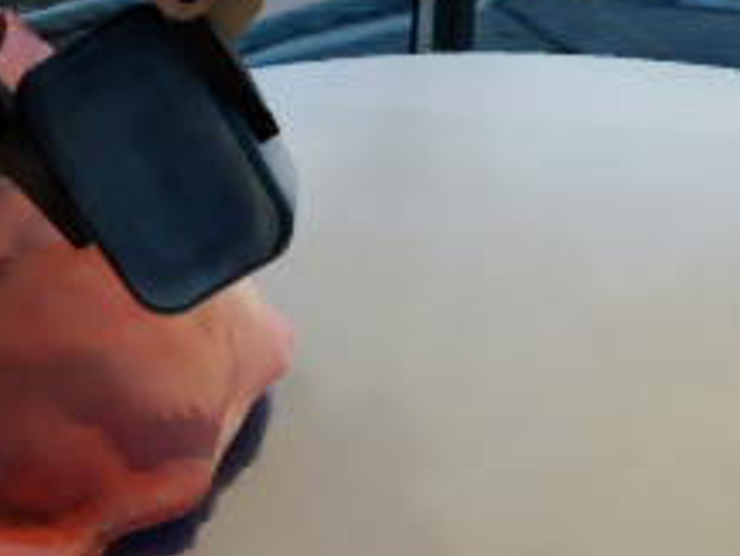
Q1. How far is the teal mint box near column 213, row 182 from where the picture was taken (metres)?
A1. About 0.266 meters.

Q2. Please report the distance between the lens and the point at column 127, row 97. Measure in metres.
A2. About 0.262 meters.

Q3. When you look at this picture and think about how far things are from the camera, which would you say is nearer, the point at column 659, row 134 or the point at column 59, row 162?
A3. The point at column 59, row 162.

Q4. Find the distance between the point at column 90, row 182 and the camera. Measure in metres.
A4. About 0.263 meters.

Q5. What's the camera depth reading for the point at column 312, row 472 (metres)?
A5. About 0.538 meters.

Q6. What depth does the camera see the point at column 277, row 537 at (metres)?
A6. About 0.500 meters.

Q7. The point at column 66, row 271: more than 0.58 meters from the lens or not?
A7. No.

